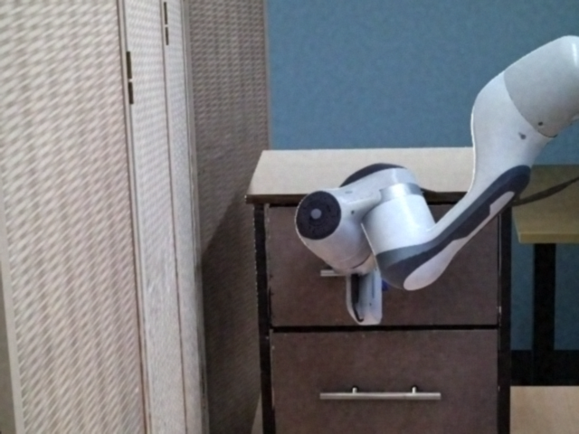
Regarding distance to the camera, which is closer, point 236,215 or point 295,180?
point 295,180

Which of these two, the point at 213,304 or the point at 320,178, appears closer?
the point at 320,178

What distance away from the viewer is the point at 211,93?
252.6cm

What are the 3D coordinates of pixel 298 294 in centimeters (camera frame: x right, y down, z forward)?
(1.5, 12.4, 234.5)

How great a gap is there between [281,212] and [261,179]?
10.9cm

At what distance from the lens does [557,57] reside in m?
1.856

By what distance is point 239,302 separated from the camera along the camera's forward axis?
271.2cm

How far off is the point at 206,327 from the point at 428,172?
486 millimetres

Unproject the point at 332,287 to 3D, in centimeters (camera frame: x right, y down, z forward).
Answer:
(6.9, 11.4, 233.8)

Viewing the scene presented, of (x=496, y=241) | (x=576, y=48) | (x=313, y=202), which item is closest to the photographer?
(x=576, y=48)

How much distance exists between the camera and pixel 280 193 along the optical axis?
2309 millimetres

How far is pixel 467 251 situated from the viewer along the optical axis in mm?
2305

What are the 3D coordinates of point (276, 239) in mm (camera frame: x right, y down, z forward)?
(-21, 35, 2322)

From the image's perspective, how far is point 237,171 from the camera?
105.05 inches

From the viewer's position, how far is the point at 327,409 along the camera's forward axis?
7.866ft

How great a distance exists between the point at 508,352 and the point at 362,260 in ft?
1.248

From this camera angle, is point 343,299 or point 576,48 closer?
point 576,48

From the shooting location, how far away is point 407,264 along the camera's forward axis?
197.8cm

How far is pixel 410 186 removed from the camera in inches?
79.87

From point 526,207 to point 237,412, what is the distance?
161.6 centimetres

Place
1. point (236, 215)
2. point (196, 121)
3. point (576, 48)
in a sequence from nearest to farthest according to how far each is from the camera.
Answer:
point (576, 48) → point (196, 121) → point (236, 215)

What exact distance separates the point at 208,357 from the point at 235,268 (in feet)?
0.631

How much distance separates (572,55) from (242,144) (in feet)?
3.123
